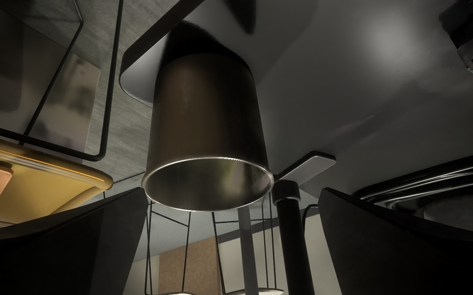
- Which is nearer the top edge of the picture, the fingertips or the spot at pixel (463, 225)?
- The fingertips
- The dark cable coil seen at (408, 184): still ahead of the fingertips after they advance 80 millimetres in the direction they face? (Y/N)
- Y
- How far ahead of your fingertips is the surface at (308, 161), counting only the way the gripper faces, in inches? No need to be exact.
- About 4 inches
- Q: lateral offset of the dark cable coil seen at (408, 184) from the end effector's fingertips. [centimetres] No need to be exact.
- 18 centimetres right
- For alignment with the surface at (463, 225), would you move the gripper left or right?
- Right
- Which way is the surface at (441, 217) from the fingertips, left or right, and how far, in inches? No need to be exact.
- 9 inches right
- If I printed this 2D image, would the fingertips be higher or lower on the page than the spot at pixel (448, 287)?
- Higher
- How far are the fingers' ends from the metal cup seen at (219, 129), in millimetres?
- About 30 millimetres
